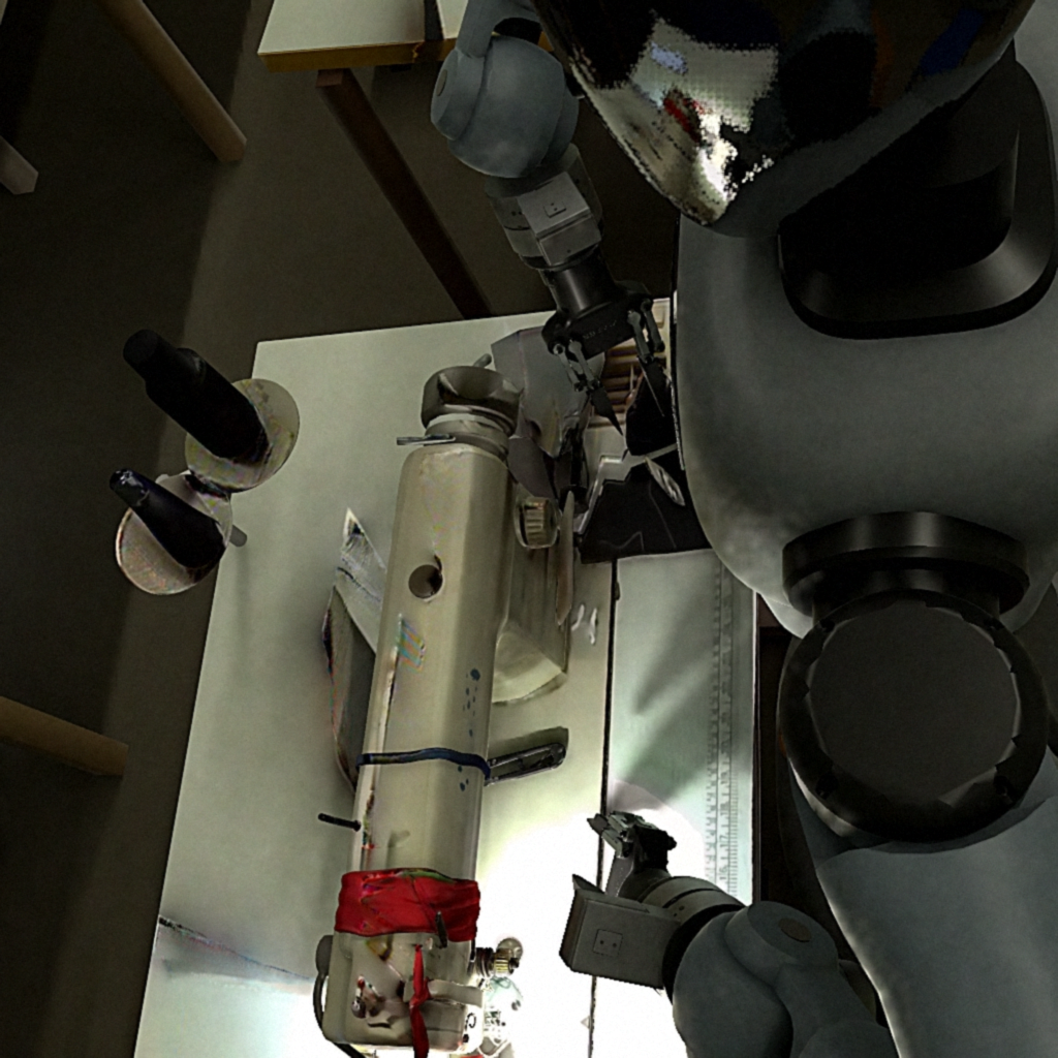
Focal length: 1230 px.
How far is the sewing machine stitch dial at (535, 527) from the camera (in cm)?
98.9
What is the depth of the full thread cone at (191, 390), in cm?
101.9
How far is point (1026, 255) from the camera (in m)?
0.48
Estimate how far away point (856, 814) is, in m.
0.47
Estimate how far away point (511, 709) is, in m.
1.08
